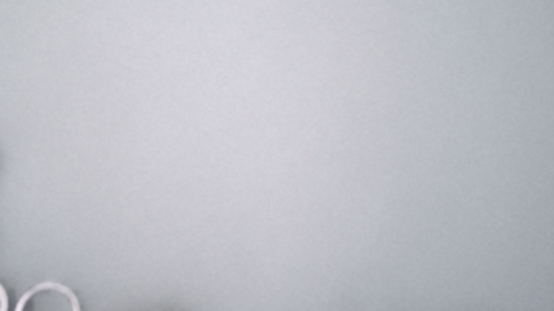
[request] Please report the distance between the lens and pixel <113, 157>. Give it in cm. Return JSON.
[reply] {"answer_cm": 14.6}
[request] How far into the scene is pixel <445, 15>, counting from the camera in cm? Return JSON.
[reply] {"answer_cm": 15.9}
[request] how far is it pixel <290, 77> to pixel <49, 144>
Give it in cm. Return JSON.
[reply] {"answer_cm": 5.3}
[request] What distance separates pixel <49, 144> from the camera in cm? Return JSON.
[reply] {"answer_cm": 14.5}
